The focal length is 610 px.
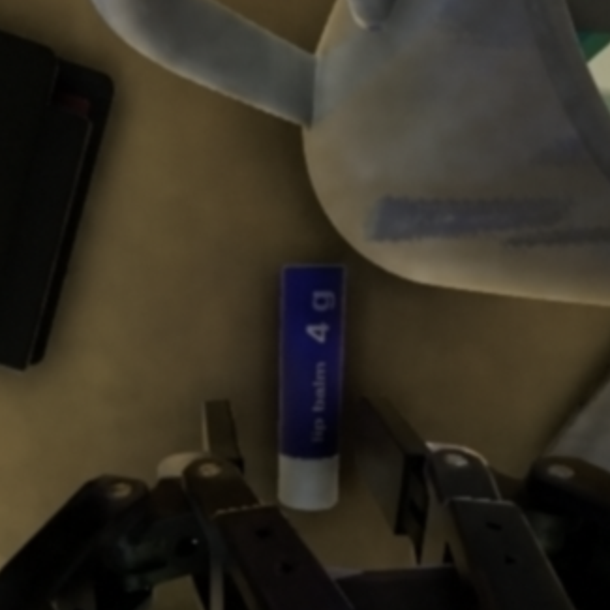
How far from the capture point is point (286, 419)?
16.9 centimetres

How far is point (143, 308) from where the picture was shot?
0.174 meters

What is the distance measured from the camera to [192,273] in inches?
6.94

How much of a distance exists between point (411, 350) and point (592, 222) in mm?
119

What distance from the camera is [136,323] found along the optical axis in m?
0.174

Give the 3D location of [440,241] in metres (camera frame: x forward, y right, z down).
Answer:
(0.112, 0.021, -0.009)

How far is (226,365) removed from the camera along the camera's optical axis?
0.179 meters

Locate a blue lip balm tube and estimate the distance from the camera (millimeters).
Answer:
(310, 331), 166 millimeters

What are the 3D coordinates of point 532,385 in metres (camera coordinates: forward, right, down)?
(0.196, 0.065, 0.027)

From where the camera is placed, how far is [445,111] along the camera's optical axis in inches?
3.28

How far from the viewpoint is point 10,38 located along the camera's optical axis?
154 mm

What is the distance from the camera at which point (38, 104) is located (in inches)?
6.13

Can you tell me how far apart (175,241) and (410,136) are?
0.095 metres
